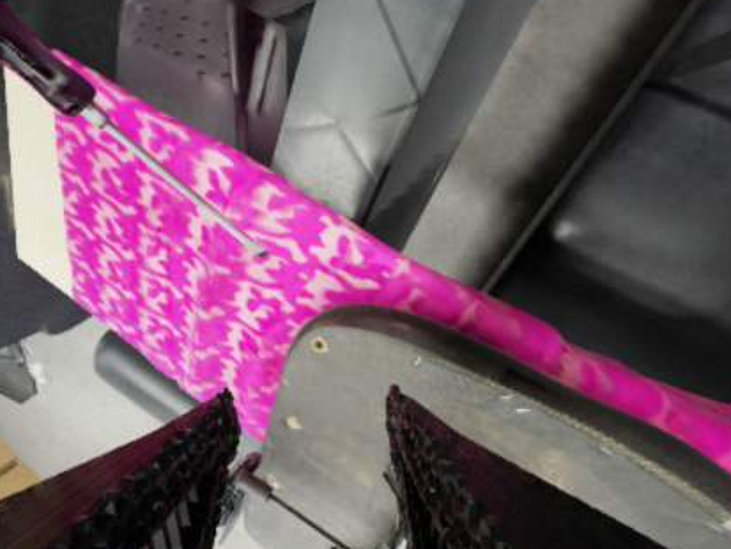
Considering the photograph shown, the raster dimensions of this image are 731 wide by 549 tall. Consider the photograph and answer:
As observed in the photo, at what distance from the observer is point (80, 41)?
791 mm

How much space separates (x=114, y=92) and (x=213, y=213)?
322 mm

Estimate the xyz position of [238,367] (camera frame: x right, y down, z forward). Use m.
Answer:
(-0.188, 0.135, 0.498)

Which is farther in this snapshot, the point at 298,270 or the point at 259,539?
the point at 259,539

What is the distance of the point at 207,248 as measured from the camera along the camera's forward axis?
1.398 feet

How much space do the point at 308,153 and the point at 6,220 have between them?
3.118ft

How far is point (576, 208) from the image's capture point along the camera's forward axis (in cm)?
65.5

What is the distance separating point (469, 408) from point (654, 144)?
1.789 ft

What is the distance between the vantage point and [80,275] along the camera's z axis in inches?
22.05

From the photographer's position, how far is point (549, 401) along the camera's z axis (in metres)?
0.29

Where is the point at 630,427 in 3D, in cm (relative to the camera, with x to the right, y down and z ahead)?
(20.5, 12.0, 29.6)

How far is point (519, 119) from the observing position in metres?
0.89

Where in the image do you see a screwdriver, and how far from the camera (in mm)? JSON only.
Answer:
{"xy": [25, 62], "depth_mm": 150}

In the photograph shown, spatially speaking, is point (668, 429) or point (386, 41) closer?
point (386, 41)

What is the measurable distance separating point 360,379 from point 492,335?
138 mm

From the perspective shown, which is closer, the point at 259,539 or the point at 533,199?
the point at 259,539

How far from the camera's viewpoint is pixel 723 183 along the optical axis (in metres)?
0.59

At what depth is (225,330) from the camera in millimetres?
475
